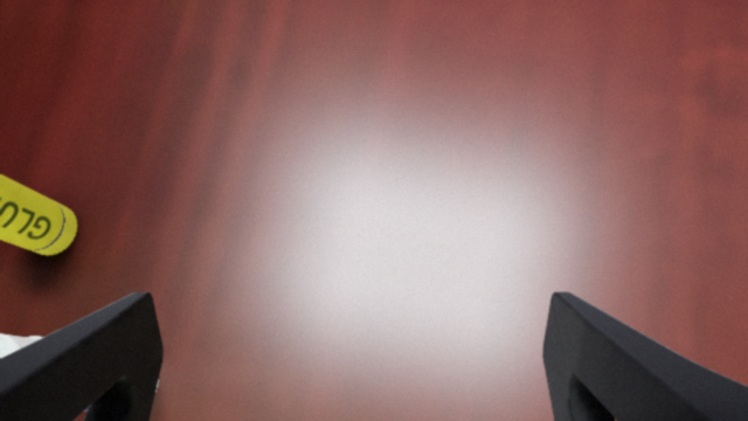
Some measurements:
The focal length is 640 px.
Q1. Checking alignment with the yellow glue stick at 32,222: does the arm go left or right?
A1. left

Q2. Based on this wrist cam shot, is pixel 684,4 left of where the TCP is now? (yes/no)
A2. no

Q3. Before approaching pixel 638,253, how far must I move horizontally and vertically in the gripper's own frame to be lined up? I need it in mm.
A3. 113 mm right, then 73 mm down

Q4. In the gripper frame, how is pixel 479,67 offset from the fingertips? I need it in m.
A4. 0.053 m right, then 0.016 m down, then 0.205 m forward

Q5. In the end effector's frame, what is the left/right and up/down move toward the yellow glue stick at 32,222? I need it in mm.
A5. 142 mm left, then 66 mm down

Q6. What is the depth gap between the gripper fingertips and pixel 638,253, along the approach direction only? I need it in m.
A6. 0.133 m

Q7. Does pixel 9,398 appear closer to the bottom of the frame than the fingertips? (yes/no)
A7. yes

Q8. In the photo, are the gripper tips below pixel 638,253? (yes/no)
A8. yes

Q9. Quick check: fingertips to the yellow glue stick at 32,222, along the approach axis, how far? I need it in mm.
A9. 146 mm

